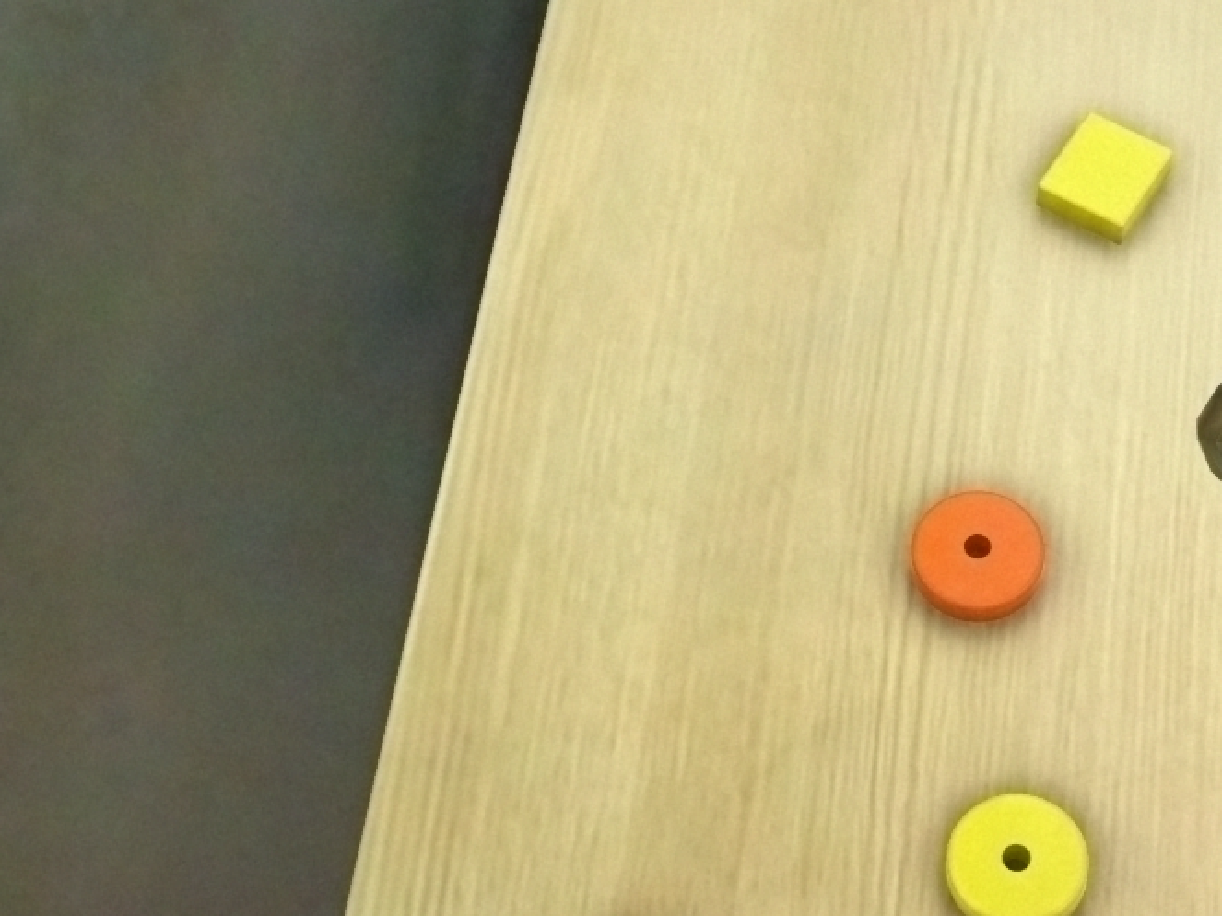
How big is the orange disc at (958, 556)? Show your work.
True size ~ 3.6 cm
Edges: (910, 556), (1044, 556)
Size in the image = 1044 - 910 = 134 px
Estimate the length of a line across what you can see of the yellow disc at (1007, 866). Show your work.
True size ~ 3.7 cm
Edges: (945, 866), (1088, 866)
Size in the image = 1088 - 945 = 143 px
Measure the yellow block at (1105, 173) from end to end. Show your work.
True size ~ 3.3 cm
Edges: (1080, 226), (1127, 129)
Size in the image = sqrt((1127 - 1080)**2 + (226 - 129)**2) = 108 px
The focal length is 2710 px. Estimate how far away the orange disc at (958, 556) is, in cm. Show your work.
Distance from the camera = focal length * true size / size in the image = 2710 * 3.6 / 134 = 72.8 cm
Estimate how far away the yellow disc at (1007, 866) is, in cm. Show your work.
Distance from the camera = focal length * true size / size in the image = 2710 * 3.7 / 143 = 70.1 cm
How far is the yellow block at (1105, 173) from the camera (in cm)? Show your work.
Distance from the camera = focal length * true size / size in the image = 2710 * 3.3 / 108 = 82.8 cm
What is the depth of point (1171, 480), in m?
0.77
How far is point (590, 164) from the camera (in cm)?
82.5
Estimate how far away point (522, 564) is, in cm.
75.6
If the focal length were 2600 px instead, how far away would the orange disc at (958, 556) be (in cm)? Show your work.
Distance from the camera = focal length * true size / size in the image = 2600 * 3.6 / 134 = 69.9 cm
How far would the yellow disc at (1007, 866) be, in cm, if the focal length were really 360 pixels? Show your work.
Distance from the camera = focal length * true size / size in the image = 360 * 3.7 / 143 = 9.3 cm
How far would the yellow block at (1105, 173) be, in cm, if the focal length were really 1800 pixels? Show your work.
Distance from the camera = focal length * true size / size in the image = 1800 * 3.3 / 108 = 55.0 cm
